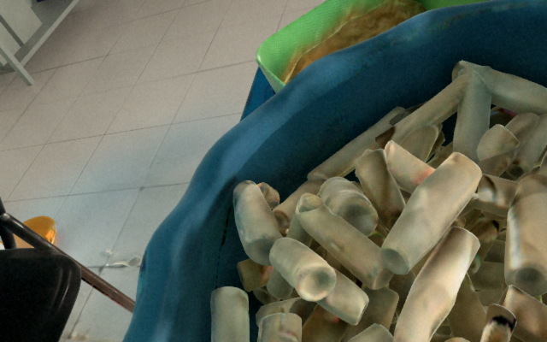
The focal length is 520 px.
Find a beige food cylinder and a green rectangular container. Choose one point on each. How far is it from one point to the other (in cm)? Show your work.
Beige food cylinder: at (427, 227), depth ≈ 13.9 cm
Green rectangular container: at (332, 18), depth ≈ 33.6 cm
Difference across the image ≈ 11.3 cm
Depth difference = 33.6 − 13.9 = 19.7 cm
Straight-line distance = √(difference across the image² + depth difference²) = √(11.3² + 19.7²) = 22.7 cm
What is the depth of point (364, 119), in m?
0.226
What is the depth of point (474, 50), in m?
0.210
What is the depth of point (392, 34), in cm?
20.9
